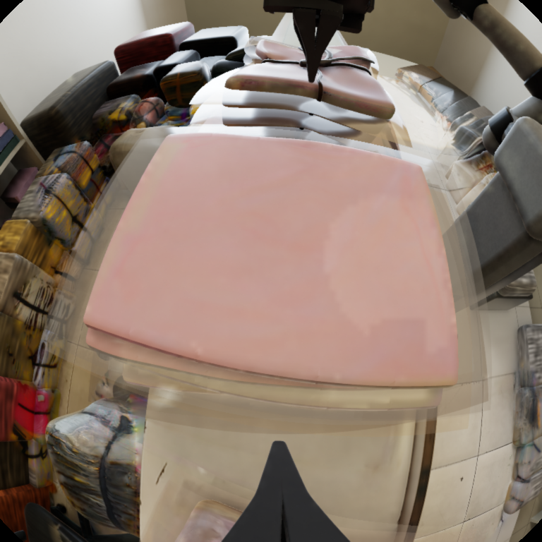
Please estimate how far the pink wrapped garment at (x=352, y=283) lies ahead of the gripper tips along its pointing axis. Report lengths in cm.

10.4 centimetres.

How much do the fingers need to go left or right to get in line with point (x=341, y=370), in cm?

Right 4.3 centimetres.

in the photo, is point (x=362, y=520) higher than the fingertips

No.

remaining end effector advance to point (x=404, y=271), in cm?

11.1 centimetres.

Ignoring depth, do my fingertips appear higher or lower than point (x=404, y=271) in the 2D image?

Lower.

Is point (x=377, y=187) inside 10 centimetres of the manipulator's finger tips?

No.

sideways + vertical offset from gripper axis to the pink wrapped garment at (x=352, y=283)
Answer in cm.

Right 5.6 centimetres and up 3.9 centimetres.

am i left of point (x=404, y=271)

Yes.

